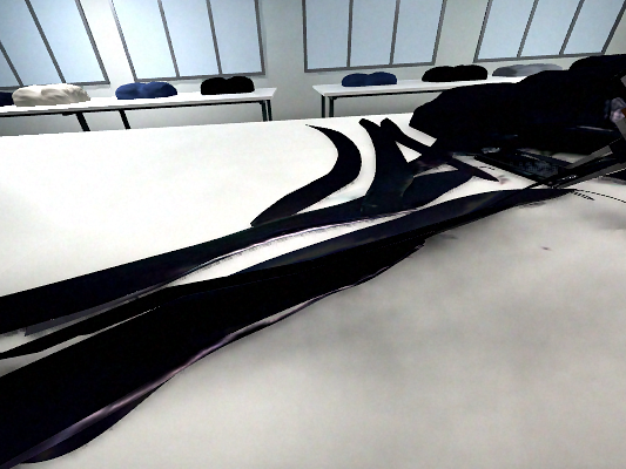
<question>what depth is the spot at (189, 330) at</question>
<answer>About 217 mm.</answer>
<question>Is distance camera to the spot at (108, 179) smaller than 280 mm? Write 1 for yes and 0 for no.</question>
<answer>0</answer>
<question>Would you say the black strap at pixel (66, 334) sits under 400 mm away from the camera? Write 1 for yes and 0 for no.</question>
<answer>1</answer>
